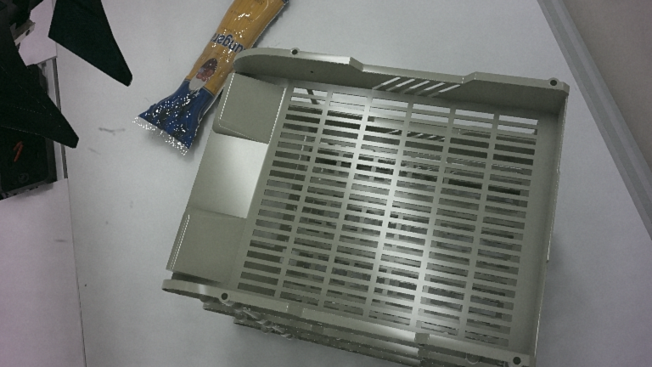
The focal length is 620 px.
- is the spot at (466,348) behind the pasta bag @ (207,67) depth-wise
- No
- Identify whichever of the spot at (17,158) and the spot at (277,204) lies farther from the camera.
- The spot at (17,158)
- Camera distance of the spot at (288,355)? Round it.
- 75 cm
- If you stretched a string from the spot at (288,355) straight to the pasta bag @ (207,67), how long would it be? Round it.
- 41 cm
- What is the direct line distance between the spot at (606,223) and the spot at (517,59)? Round it.
- 25 cm
- Estimate the camera's range to the spot at (230,333). Round it.
- 77 cm
- Distance of the spot at (277,204) relative to the spot at (17,158)? Round it.
- 43 cm
